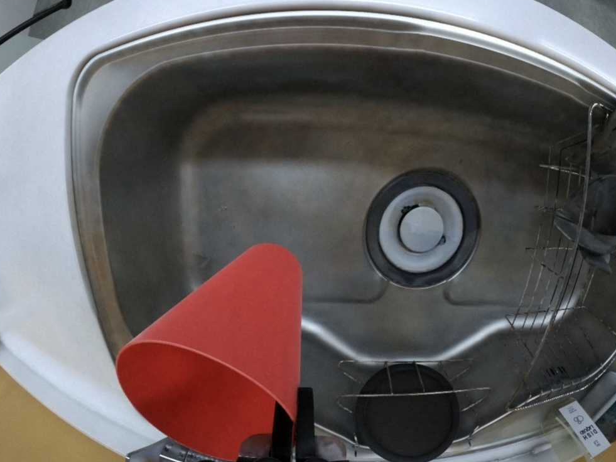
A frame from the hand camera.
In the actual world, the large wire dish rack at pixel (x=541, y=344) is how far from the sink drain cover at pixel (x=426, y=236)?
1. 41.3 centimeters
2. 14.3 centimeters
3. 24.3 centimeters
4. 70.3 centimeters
3

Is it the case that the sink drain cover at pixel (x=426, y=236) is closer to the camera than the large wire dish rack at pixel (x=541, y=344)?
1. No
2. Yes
1

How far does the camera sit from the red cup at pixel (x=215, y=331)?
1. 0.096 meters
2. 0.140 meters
1

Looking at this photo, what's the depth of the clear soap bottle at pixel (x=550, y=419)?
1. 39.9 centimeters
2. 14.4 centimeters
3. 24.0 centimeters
3

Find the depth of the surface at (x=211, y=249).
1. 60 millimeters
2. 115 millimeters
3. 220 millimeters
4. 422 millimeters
4

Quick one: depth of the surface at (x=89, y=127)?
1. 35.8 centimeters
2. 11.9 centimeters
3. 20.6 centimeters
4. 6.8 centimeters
3

